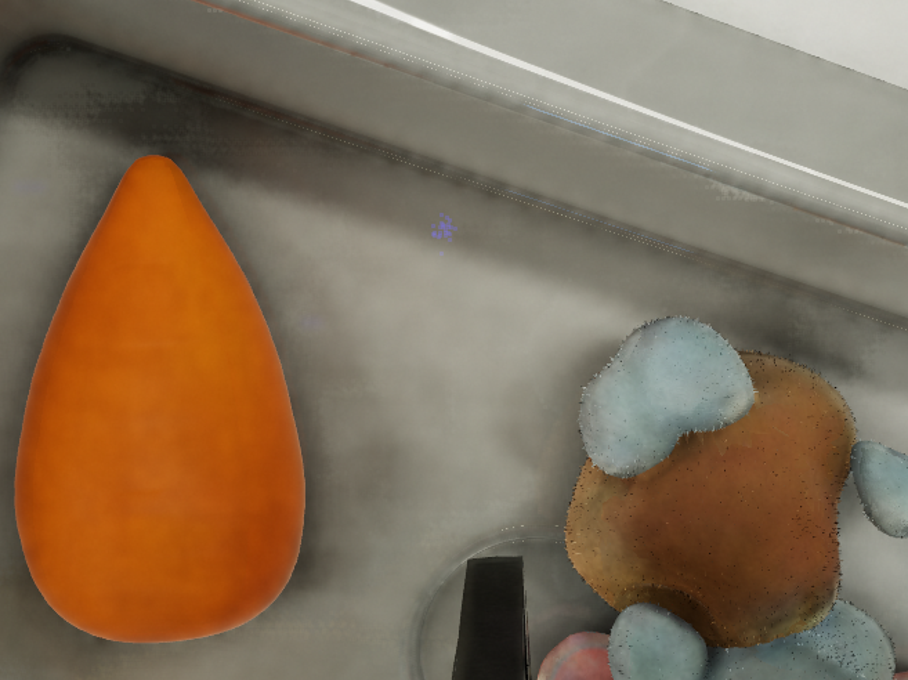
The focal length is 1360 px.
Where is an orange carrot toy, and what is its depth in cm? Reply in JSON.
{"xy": [192, 445], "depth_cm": 18.3}
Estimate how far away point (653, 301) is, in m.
0.215
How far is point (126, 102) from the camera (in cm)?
20.2
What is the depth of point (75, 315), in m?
0.187
